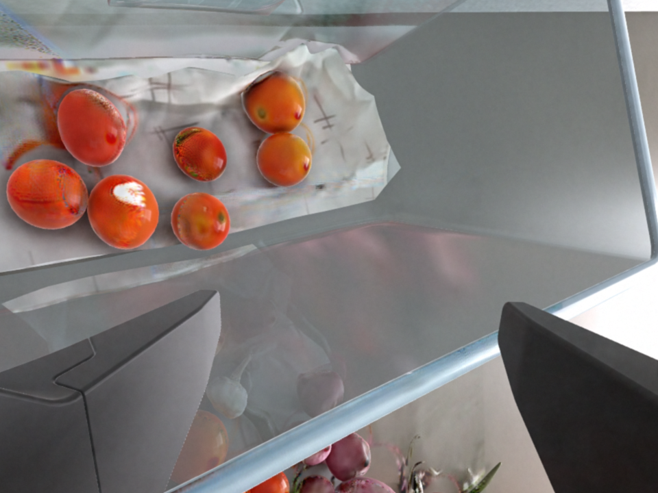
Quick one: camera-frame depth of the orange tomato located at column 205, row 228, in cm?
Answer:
38.1 centimetres
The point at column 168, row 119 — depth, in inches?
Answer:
16.0 inches
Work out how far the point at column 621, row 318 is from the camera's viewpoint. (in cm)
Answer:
82.6 centimetres
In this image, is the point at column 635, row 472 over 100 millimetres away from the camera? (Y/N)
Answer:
N
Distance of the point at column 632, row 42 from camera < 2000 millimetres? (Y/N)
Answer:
Y
